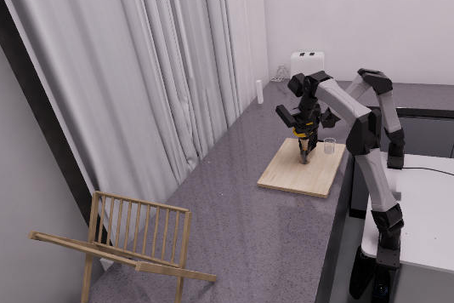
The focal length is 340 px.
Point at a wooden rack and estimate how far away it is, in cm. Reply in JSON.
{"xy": [99, 252], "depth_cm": 71.0}
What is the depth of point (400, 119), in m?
1.86
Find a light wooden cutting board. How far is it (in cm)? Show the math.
Location: (298, 176)
Endpoints: (272, 160), (336, 171)
Apparent size = sqrt((336 - 272)^2 + (171 - 160)^2) = 65 px
Actual size ≈ 27.6 cm
Depth = focal length * actual size / apparent size = 340 * 27.6 / 65 = 144.4 cm
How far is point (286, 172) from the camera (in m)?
1.39
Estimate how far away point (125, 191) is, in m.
1.13
